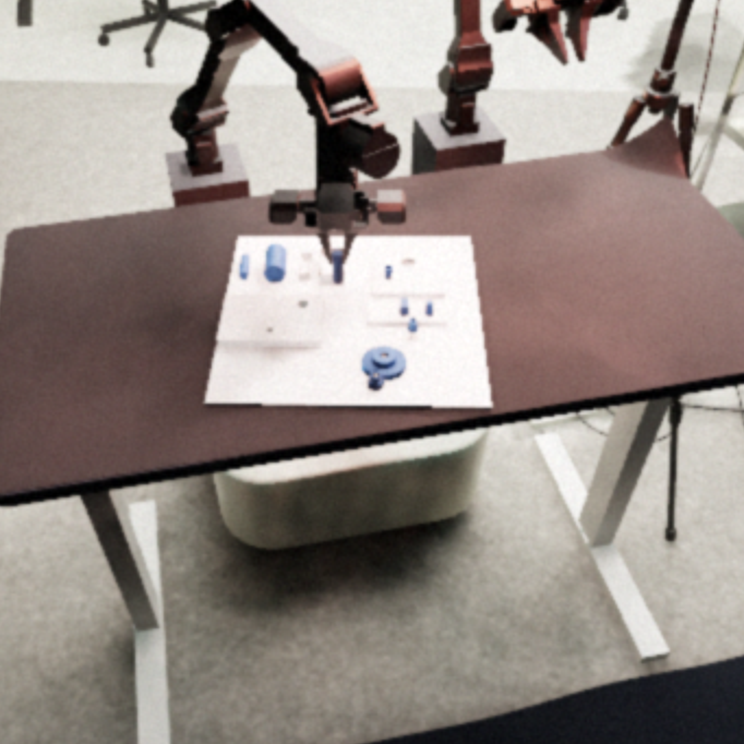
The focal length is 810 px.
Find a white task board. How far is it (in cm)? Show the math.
Position in the image: (276, 334)
Opposite edges: (220, 324), (481, 324)
Size in pixels = 481 - 220 = 261 px
True size ≈ 38.1 cm
Distance = focal length × true size / size in pixels = 810 × 38.1 / 261 = 118.2 cm
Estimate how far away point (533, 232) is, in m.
1.34
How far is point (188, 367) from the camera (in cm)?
114.9
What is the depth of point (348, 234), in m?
1.13
